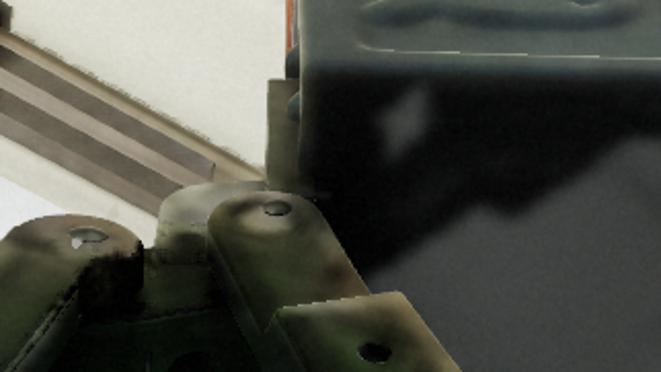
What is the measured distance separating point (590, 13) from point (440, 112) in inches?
1.12

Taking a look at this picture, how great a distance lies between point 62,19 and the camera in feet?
0.972

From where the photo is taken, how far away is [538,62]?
13.3cm

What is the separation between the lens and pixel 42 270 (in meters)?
0.111

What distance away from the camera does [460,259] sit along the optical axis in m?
0.141

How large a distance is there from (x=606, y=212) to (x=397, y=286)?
2.5 centimetres

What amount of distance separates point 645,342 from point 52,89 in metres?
0.186

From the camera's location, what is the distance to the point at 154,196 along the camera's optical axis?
27.5 centimetres

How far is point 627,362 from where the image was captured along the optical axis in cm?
14.8

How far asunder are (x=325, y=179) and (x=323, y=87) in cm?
1.1

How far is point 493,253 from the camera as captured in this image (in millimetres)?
141

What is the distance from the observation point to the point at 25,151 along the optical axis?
259 mm

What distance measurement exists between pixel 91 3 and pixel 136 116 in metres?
0.030

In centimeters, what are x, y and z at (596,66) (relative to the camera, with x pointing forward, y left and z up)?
(13.3, -2.8, 1.3)

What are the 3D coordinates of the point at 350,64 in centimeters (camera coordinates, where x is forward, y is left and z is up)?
(13.1, -0.2, 1.3)

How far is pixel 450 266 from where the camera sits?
0.463 feet

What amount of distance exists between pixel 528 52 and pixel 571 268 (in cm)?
2.5

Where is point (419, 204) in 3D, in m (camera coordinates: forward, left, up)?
(0.138, -0.010, -0.002)
